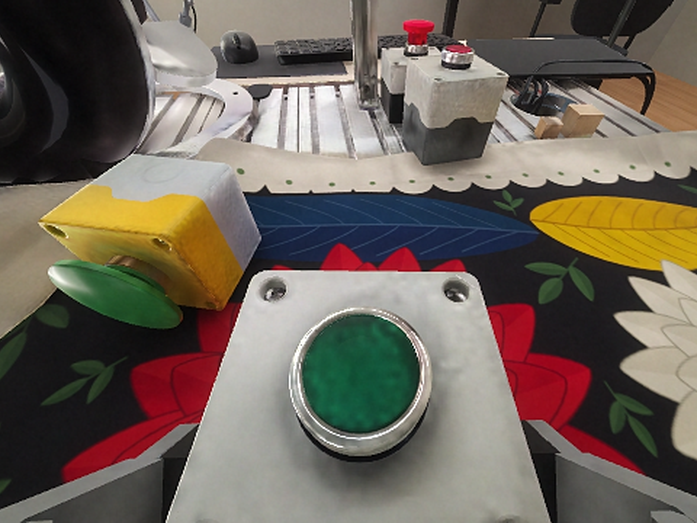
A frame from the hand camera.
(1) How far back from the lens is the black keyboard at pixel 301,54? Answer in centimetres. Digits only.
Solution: 50.4
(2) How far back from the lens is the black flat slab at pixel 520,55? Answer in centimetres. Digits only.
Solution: 47.2
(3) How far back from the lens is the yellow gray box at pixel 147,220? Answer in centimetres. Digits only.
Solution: 15.1
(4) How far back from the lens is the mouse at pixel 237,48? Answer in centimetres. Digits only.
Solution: 51.2
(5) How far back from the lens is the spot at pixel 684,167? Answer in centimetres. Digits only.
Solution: 26.1
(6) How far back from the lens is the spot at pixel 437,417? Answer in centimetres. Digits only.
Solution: 6.0
